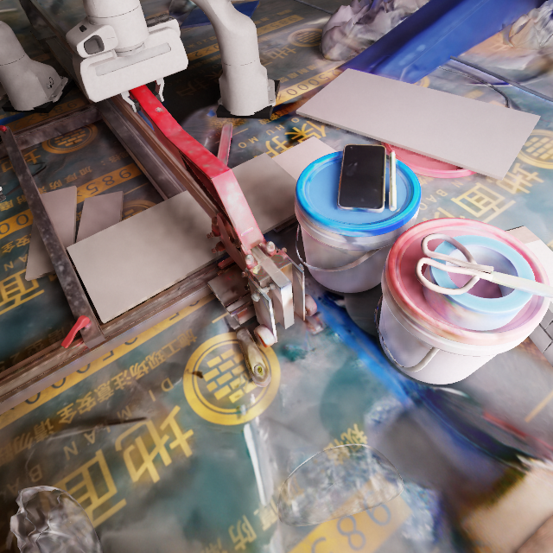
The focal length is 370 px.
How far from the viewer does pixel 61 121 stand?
1.136m

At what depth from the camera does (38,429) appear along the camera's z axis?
2.068 feet

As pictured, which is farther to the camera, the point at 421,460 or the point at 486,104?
the point at 486,104

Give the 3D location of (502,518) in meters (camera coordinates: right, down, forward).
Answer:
(0.312, 0.335, 0.510)

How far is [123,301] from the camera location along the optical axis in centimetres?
71.4

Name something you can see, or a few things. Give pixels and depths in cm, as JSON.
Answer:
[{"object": "large pale panel", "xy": [497, 132], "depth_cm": 97.8}, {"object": "transparent wrap", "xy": [360, 479], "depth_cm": 53.4}, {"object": "tape roll", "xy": [486, 316], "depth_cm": 44.6}, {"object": "white bucket", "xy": [412, 343], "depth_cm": 54.4}, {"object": "phone", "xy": [362, 166], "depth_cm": 65.6}]

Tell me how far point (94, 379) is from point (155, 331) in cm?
13.4

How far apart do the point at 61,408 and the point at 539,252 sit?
91.8cm

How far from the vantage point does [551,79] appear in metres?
1.165

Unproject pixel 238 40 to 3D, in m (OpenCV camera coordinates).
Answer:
(-0.102, -0.629, 0.983)

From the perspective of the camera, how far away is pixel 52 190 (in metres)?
1.017

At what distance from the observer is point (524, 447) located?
1.840 ft

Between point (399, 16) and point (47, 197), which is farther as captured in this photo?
point (399, 16)

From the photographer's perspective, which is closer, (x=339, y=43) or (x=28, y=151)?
(x=28, y=151)

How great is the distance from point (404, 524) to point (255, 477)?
0.219m

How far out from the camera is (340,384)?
638 millimetres

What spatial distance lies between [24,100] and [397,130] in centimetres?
121.1

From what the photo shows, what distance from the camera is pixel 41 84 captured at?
1232mm
